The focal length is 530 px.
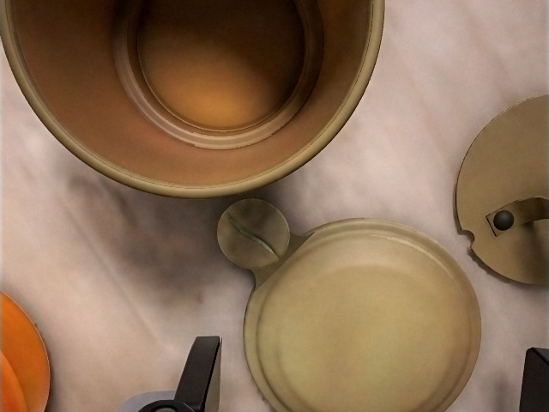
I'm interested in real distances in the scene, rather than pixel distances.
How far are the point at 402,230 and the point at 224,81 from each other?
0.069m

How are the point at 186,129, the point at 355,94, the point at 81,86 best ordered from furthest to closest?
the point at 186,129, the point at 81,86, the point at 355,94

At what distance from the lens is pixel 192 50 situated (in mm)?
153

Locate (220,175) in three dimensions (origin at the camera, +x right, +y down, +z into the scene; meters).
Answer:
(-0.011, -0.006, 0.110)

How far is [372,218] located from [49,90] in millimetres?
97

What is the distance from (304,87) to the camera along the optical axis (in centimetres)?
14.7

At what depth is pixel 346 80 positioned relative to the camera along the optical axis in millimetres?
104

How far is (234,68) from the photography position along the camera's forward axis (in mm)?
154

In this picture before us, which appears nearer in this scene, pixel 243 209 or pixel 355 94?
pixel 355 94

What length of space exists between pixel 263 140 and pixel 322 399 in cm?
8.0

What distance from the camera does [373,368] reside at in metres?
0.159

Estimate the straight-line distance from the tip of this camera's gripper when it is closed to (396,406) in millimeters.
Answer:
18

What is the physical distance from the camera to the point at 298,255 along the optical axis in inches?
6.31

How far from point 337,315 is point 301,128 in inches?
2.45

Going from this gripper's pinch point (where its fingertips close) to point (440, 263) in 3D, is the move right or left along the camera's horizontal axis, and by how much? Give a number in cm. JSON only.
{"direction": "right", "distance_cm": 2.3}

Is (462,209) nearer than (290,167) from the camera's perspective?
No

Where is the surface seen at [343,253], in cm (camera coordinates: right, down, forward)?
(2.0, 1.4, 15.7)

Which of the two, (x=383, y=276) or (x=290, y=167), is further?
(x=383, y=276)

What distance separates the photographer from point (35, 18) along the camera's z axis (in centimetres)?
10.5

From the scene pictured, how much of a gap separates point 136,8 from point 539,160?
0.408 feet

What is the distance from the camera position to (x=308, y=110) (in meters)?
0.134

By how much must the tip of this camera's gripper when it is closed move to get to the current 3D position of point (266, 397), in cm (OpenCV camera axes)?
(-3.0, 1.5, 0.5)

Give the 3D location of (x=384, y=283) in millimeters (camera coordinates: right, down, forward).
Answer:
(32, 23, 156)

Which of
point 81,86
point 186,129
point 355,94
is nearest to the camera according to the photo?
point 355,94

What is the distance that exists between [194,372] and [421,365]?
0.073 metres

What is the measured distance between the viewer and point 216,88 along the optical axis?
15.5cm
